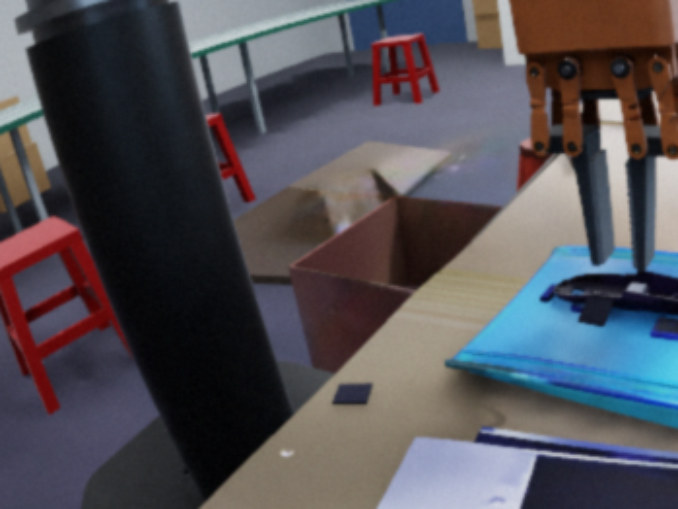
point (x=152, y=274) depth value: 57.8 centimeters.
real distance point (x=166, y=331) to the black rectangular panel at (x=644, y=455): 46.8 centimeters.
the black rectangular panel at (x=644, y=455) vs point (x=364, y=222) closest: The black rectangular panel at (x=644, y=455).
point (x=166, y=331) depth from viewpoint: 60.4 centimeters.
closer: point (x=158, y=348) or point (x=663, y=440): Point (x=663, y=440).
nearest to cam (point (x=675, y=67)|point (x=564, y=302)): Point (x=675, y=67).
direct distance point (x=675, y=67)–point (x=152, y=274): 47.7 centimeters.
